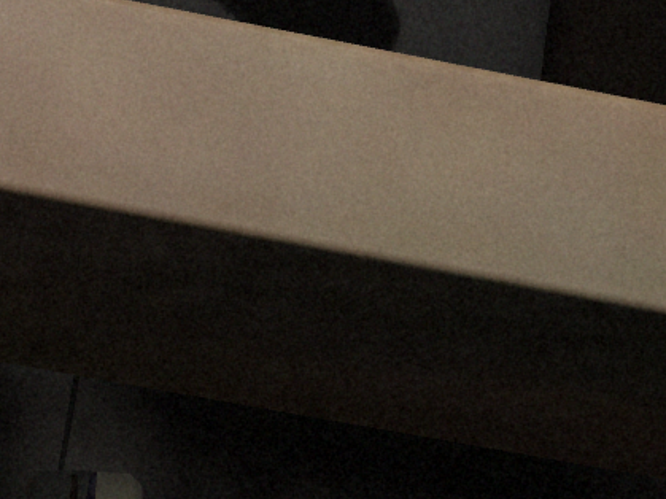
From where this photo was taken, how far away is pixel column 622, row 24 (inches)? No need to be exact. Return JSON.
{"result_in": 9}
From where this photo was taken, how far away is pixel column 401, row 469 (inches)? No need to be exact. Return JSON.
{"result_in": 41}
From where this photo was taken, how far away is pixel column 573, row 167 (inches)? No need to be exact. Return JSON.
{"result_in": 7}
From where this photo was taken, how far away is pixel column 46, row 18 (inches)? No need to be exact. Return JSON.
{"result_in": 6}
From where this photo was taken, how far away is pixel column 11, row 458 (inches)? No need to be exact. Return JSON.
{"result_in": 40}
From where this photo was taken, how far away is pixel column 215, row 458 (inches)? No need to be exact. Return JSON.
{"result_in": 41}
